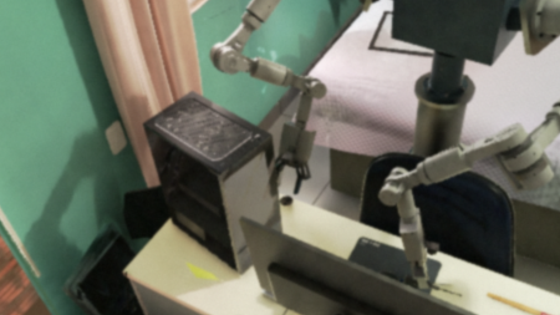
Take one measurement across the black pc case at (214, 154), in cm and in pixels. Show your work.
True size ≈ 51.7 cm
Edges: (196, 92), (249, 268)
Apparent size = √((249 - 196)² + (268 - 92)²) = 184 px
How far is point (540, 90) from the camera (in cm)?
224.2
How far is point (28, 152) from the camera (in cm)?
191.1
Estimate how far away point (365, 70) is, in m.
2.443
